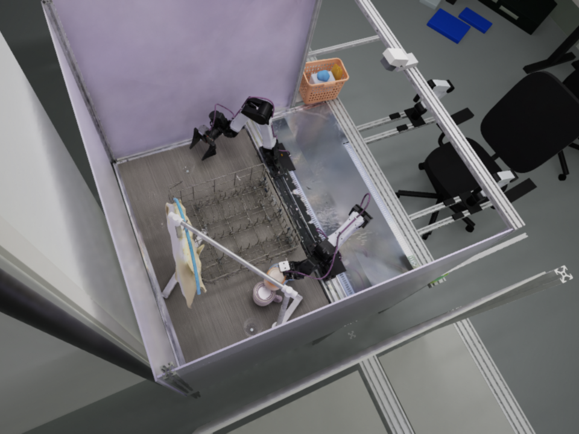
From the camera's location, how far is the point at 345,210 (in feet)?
7.451

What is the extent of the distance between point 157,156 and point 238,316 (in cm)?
94.0

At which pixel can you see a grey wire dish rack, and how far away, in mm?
[289, 231], 2083 mm

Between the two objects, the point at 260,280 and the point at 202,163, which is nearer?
the point at 260,280

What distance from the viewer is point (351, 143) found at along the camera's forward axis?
8.067 feet

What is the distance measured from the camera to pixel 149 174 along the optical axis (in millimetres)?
2177

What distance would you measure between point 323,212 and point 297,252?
272 millimetres

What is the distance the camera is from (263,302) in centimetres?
191.5

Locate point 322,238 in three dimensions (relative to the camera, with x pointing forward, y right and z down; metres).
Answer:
(2.181, 0.166, 0.109)

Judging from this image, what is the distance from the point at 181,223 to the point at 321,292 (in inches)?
32.90

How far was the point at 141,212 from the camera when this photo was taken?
2086mm

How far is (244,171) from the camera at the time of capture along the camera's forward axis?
2271mm

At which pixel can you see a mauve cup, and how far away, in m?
[262,293], 1.930 m

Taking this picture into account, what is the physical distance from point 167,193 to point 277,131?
2.323ft

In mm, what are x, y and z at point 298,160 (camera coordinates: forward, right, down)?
(2354, 51, -309)

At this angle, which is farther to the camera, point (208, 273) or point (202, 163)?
point (202, 163)

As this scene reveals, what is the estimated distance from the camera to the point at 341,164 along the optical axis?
238.5 centimetres

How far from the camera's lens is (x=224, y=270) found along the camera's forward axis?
6.547 ft

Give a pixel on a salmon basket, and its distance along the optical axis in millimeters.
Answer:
(307,95), 2445 millimeters

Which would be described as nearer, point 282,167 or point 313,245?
point 313,245
